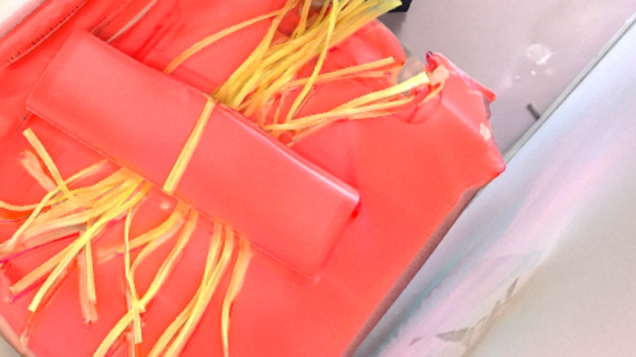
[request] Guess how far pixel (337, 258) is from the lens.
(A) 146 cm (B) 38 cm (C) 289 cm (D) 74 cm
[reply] D
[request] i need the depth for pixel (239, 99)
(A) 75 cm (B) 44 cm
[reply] A
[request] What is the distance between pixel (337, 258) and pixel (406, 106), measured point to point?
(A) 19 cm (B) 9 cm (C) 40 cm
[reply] A
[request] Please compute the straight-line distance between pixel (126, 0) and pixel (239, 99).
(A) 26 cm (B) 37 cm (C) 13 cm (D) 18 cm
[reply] D
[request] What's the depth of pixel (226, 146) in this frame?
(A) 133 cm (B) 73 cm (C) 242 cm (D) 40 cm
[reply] B
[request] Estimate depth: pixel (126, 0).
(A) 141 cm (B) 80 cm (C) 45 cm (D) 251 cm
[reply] B
